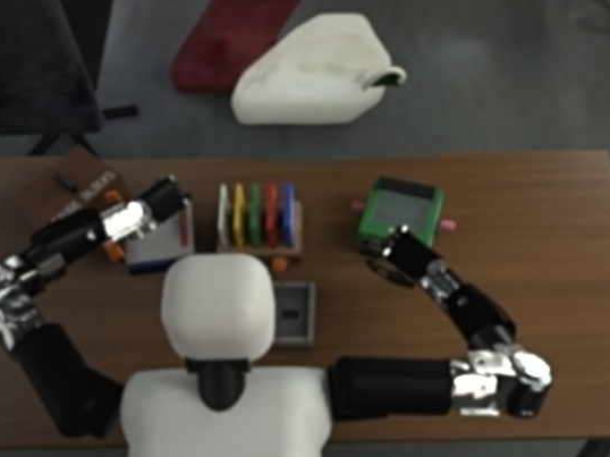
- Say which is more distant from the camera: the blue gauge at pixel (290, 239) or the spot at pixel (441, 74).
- Farther: the spot at pixel (441, 74)
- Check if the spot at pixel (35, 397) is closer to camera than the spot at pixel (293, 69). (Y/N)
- Y.
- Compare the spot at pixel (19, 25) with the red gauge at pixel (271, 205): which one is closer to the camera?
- The red gauge at pixel (271, 205) is closer to the camera.
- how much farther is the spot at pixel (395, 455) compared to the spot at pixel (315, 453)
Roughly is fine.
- Looks like 1.1 meters.
